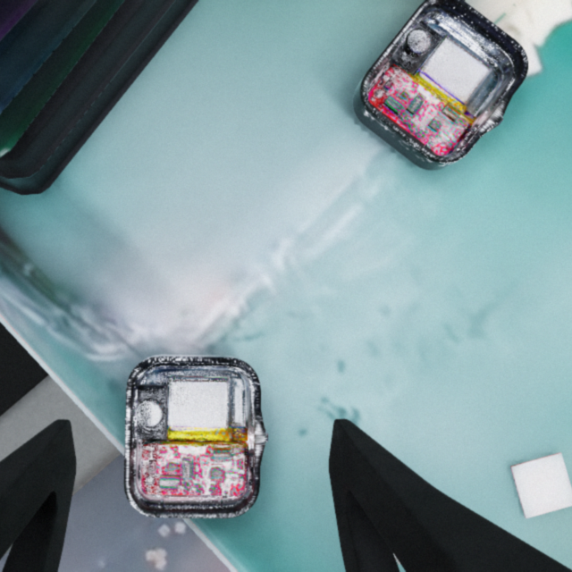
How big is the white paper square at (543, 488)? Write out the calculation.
Real span ≈ 1.6 cm
Edges: (535, 459), (551, 512)
Span in pixels = sqrt((551 - 535)^2 + (512 - 459)^2) = 55 px
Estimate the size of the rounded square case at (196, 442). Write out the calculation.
Real span ≈ 4.4 cm
Edges: (196, 355), (196, 518)
Span in pixels = 518 - 355 = 163 px
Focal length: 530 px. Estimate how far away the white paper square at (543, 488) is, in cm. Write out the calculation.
Depth = focal length * real span / span in pixels = 530 * 1.6 / 55 = 15.4 cm
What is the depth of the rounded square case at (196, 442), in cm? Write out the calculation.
Depth = focal length * real span / span in pixels = 530 * 4.4 / 163 = 14.3 cm
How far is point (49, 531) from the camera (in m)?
0.101
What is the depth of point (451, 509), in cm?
7.5
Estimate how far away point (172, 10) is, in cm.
16.0
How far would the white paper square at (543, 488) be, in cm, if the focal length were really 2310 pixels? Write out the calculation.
Depth = focal length * real span / span in pixels = 2310 * 1.6 / 55 = 67.2 cm
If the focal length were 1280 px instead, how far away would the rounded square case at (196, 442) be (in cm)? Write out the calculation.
Depth = focal length * real span / span in pixels = 1280 * 4.4 / 163 = 34.6 cm
